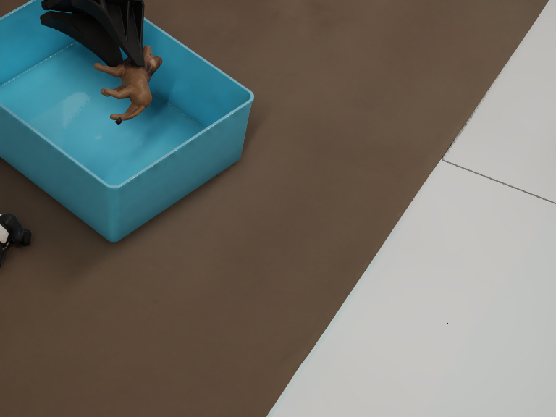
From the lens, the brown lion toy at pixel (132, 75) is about 2.3 m away.
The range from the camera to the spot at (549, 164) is 2.4 m.
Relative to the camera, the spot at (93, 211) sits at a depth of 2.3 m.
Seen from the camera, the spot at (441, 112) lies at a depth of 2.5 m.
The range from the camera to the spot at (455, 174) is 2.4 m.
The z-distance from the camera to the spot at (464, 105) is 2.5 m.
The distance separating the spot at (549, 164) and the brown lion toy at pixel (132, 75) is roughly 0.6 m.
